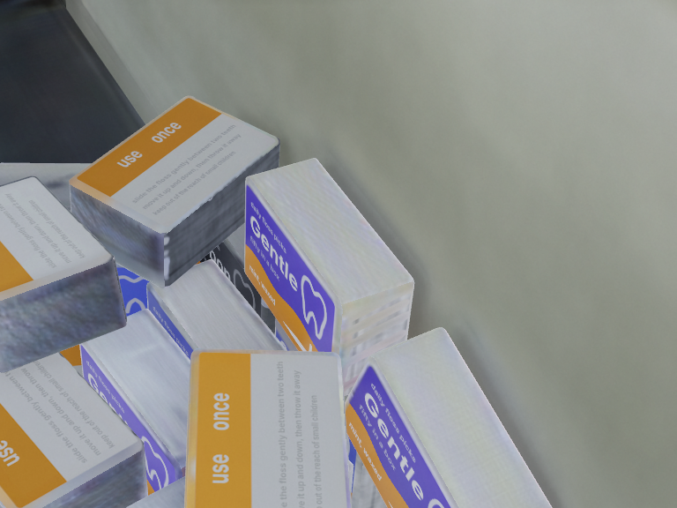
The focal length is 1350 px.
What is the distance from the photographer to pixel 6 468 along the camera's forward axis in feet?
1.645

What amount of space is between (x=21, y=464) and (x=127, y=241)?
0.119m

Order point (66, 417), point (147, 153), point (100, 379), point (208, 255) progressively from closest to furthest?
point (66, 417), point (100, 379), point (147, 153), point (208, 255)

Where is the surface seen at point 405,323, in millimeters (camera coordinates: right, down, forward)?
(27, 27, 537)

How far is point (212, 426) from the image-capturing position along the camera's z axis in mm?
489

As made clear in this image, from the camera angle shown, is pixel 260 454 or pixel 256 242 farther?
pixel 256 242

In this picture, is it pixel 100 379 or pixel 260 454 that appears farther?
pixel 100 379

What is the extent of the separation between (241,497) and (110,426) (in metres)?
0.076

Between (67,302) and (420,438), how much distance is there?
0.498ft

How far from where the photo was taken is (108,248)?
0.594 meters

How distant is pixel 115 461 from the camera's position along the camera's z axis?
508 mm

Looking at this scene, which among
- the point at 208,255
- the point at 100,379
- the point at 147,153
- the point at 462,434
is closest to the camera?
the point at 462,434

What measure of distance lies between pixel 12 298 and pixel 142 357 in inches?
2.67

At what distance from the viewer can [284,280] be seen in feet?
1.828

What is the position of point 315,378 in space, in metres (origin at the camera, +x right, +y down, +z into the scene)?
(-0.009, 0.047, 0.510)

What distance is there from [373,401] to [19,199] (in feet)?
0.604

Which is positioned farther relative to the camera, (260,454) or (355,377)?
(355,377)

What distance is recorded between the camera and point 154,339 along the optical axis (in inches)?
22.43

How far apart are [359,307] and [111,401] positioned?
4.73 inches

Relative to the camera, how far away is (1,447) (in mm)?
509

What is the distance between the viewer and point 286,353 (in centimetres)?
51.8

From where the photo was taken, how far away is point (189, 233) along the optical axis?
0.583 m

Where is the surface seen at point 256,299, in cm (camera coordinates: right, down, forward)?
(-3.7, 2.0, 60.7)
